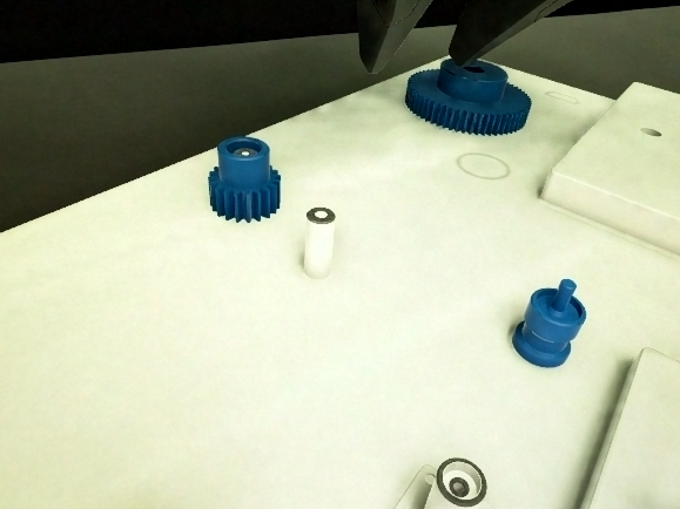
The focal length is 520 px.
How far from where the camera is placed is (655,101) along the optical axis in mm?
257

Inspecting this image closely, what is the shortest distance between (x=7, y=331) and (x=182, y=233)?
0.167ft

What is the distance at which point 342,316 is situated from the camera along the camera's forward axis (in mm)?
136

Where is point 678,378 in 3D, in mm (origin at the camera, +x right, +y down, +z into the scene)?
(79, 29, 115)

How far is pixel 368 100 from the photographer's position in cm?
25.7

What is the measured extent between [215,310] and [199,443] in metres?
0.038

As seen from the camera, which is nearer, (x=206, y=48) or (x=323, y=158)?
(x=323, y=158)

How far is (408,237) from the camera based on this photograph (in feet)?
0.546

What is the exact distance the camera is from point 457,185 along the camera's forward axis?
0.196 m

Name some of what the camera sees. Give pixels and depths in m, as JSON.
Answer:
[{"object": "blue stepped cylinder", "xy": [550, 313], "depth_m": 0.122}]

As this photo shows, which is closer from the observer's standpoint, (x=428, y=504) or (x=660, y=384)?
(x=428, y=504)

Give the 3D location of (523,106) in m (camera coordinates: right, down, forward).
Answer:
(0.089, -0.072, 0.243)

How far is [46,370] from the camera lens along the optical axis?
0.382 ft

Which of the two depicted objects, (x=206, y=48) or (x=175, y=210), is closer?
(x=175, y=210)

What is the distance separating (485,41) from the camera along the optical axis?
20.6cm

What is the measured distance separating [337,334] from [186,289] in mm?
43

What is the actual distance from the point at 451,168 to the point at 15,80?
0.207 meters

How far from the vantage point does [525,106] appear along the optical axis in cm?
24.4
